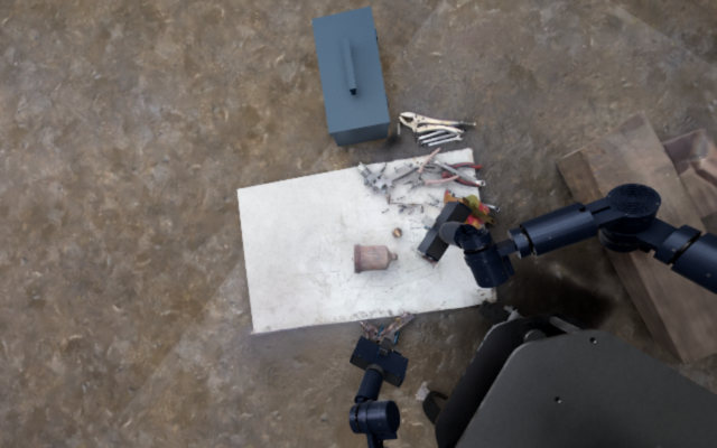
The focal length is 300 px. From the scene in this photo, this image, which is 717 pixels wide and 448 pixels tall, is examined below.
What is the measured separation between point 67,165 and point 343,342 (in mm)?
1251

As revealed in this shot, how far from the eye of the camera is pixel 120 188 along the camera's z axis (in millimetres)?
1137

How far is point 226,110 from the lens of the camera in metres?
1.114

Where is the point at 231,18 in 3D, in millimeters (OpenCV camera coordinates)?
(-477, -771, 1127)

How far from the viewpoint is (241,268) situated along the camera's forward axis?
108.4 centimetres

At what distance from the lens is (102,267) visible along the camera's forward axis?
1131 millimetres

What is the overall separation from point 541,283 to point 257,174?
1.050 metres

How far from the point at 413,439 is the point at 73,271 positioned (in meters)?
1.385

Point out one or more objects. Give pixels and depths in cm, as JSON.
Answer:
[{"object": "silver locking pliers", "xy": [433, 126], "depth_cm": 102.6}, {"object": "dark tool box", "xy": [356, 66], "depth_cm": 91.9}, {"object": "spray gun paint cup", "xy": [372, 260], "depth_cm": 95.4}, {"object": "silver spray gun", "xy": [373, 178], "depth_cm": 102.3}]

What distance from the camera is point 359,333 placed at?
3.407 feet

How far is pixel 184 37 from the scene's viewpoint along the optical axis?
1.140 meters

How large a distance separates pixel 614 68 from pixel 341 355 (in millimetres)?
1335

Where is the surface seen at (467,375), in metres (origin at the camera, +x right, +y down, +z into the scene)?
(0.276, 0.384, 0.760)

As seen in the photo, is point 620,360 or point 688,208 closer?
point 620,360

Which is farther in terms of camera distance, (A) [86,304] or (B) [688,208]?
(A) [86,304]

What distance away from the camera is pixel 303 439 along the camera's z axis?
1.041 m

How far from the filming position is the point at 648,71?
0.992 meters

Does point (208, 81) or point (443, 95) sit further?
point (208, 81)
